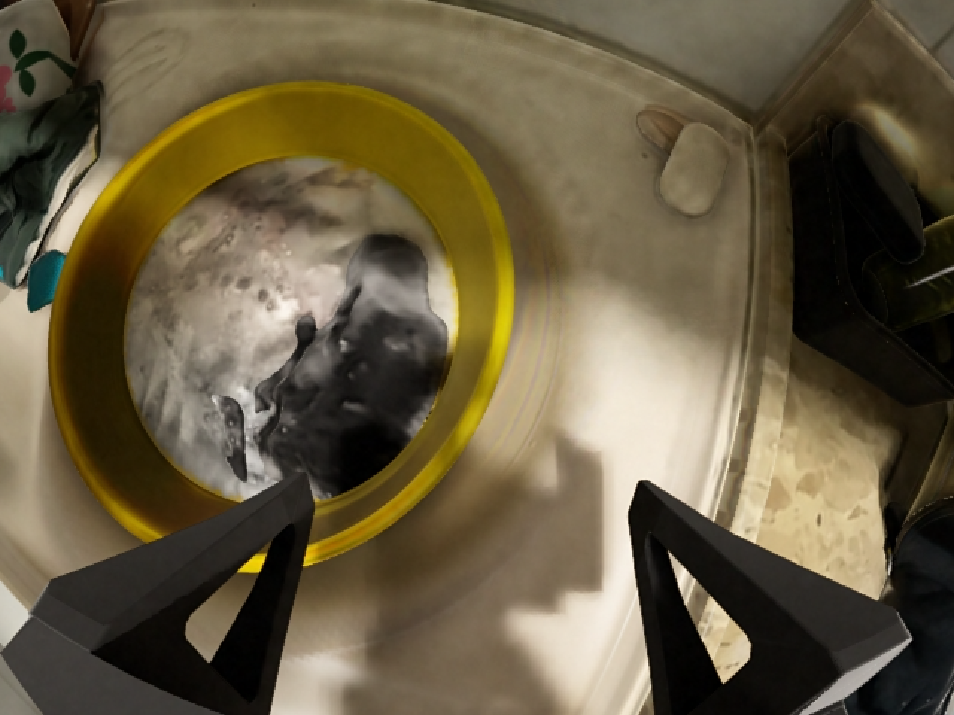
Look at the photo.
Left/right offset of the beige soap bar with respect to the end effector? Use a full sentence.
Compared with the fingertips, the beige soap bar sits off to the side by 5.4 inches right.

Left/right offset of the black clothes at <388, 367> with respect to the end effector? Use a full sentence.
Compared with the fingertips, the black clothes sit off to the side by 2.3 inches left.

Left/right offset of the point at <261, 139> with respect to the end effector? Use a full sentence.
Compared with the fingertips, the point at <261, 139> sits off to the side by 7.1 inches left.

Left/right offset of the point at <443, 133> with respect to the end effector? Use a full sentence.
Compared with the fingertips, the point at <443, 133> sits off to the side by 0.9 inches left.

Left/right offset of the point at <453, 250> with respect to the end effector? Use a full sentence.
Compared with the fingertips, the point at <453, 250> sits off to the side by 0.7 inches left.

How much approach distance remains between the fingertips and the black clothes? Use a full sentence.
Depth-wise, along the approach, the black clothes lie in front of the fingers by 6.4 inches.

Tell me how much farther the gripper must advance to line up with the beige soap bar. Use a full sentence.
To be level with the beige soap bar, the gripper must still advance 6.6 inches.

